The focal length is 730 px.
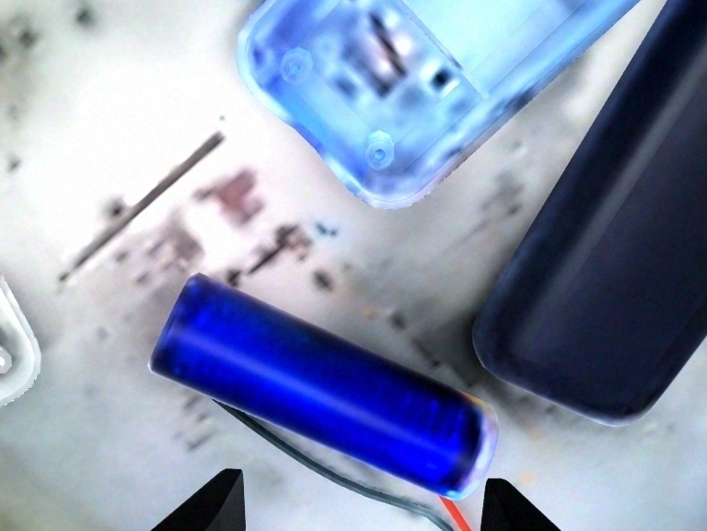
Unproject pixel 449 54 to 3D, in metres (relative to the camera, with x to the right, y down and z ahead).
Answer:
(0.017, -0.037, 0.129)

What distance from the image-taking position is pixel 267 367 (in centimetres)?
13.8

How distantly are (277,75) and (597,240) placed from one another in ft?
0.22

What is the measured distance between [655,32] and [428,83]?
4.1 cm

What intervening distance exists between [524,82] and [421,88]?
0.061 feet

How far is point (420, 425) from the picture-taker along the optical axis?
143 millimetres

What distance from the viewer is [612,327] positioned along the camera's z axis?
0.467 feet

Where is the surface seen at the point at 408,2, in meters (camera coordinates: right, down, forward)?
(0.010, -0.047, 0.130)

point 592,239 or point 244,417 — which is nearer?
point 592,239

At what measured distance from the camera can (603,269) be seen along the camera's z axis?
0.452 feet

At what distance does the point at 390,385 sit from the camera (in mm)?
144

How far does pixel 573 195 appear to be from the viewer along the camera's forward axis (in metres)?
0.14

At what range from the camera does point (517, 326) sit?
14.3cm

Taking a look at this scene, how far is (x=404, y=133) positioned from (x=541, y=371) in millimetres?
55

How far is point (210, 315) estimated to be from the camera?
0.448ft

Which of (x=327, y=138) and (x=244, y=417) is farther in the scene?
(x=244, y=417)
